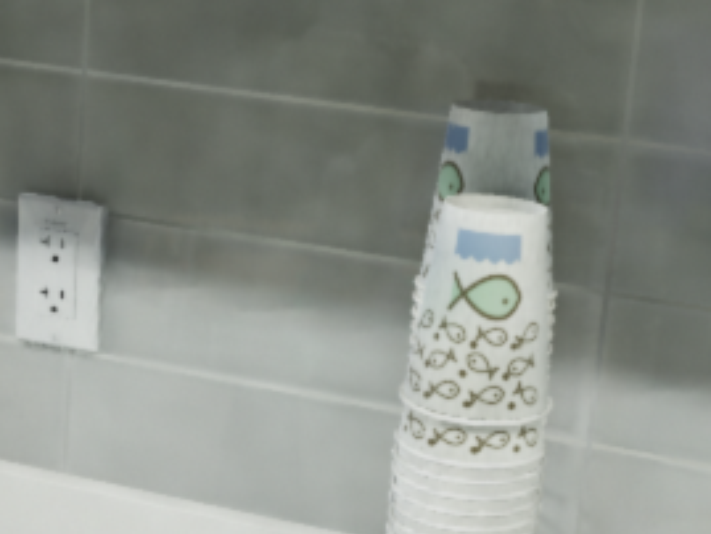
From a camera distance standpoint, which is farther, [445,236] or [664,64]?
[664,64]

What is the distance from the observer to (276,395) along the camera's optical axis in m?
1.156

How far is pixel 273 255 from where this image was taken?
1.137 meters

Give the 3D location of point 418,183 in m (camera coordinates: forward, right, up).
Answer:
(1.087, 0.043, 0.057)

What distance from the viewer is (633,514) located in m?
1.072

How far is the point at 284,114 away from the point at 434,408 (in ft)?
1.027

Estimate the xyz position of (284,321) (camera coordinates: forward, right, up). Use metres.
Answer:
(1.143, -0.051, -0.039)

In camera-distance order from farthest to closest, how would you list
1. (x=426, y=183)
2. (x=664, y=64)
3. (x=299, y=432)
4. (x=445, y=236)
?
(x=299, y=432), (x=426, y=183), (x=664, y=64), (x=445, y=236)

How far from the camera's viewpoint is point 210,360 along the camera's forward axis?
3.842 ft

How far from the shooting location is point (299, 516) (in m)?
1.167

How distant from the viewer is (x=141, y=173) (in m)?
1.164

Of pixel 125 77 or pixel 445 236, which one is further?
pixel 125 77

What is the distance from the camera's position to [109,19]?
45.32 inches

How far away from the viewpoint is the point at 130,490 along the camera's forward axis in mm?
1212

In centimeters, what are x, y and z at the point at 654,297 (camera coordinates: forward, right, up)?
(104.0, 19.7, -2.0)

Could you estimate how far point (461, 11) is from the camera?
3.458 ft

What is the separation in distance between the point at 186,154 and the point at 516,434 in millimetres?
380

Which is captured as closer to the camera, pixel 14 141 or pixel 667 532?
pixel 667 532

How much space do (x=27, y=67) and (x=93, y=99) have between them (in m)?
0.058

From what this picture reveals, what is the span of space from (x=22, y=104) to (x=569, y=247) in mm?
424

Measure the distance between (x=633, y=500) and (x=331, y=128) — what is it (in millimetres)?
328

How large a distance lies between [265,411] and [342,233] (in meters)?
0.147

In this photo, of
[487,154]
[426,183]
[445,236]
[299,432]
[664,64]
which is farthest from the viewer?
[299,432]
